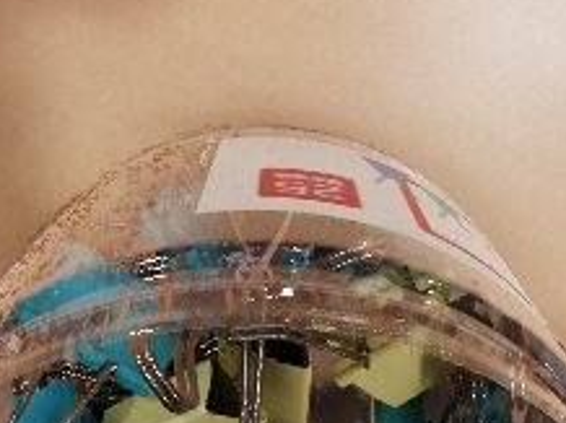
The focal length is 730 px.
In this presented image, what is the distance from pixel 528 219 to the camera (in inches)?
5.31

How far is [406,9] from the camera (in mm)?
123

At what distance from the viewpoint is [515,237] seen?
136mm

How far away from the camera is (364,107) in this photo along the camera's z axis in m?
0.128

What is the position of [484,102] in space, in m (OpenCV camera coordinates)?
(0.035, -0.019, 0.128)

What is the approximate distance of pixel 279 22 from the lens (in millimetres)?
124

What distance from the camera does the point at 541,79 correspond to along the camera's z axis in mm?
127

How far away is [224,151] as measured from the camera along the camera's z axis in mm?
111

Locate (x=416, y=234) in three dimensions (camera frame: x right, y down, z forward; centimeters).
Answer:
(1.6, 0.3, 8.7)

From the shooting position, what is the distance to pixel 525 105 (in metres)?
0.128

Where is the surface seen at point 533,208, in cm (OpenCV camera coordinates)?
(4.7, 0.0, 13.4)

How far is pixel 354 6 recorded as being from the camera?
0.123 meters
